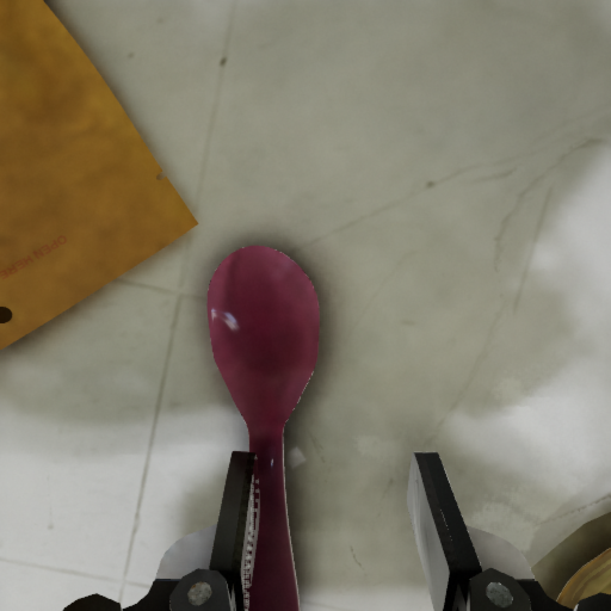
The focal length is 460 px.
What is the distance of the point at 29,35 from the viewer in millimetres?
135

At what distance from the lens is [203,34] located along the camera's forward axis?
14.1cm

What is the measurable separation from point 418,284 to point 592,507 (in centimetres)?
10.4

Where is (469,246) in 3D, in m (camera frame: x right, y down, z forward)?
(0.054, -0.019, 0.151)

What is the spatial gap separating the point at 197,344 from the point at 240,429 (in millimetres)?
33

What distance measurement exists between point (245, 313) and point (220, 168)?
0.047 m

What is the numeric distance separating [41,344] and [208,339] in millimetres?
56

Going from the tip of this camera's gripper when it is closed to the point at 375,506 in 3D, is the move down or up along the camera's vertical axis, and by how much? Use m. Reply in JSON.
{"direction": "down", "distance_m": 0.022}

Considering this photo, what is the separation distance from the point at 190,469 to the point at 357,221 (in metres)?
0.104

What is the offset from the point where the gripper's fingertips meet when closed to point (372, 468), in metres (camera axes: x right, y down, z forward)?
(0.015, 0.008, 0.023)

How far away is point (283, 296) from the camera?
145 millimetres

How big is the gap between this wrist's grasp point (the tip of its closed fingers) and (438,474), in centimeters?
3.1

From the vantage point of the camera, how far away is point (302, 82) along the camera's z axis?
0.469ft

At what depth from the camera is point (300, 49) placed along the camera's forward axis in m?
0.141

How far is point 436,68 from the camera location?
0.143m

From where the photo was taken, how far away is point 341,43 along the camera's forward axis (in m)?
0.141

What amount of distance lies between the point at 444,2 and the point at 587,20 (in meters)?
0.044

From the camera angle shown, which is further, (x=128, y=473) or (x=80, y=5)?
(x=128, y=473)

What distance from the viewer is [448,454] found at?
0.162m

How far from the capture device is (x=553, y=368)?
0.518 ft

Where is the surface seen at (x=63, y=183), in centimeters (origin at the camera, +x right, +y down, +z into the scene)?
(-7.3, -3.7, 14.0)

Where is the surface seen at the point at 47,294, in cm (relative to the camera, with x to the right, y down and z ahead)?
(-8.2, -0.4, 14.6)

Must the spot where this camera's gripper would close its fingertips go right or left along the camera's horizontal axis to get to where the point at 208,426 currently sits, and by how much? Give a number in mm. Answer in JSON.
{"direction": "left", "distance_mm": 43}
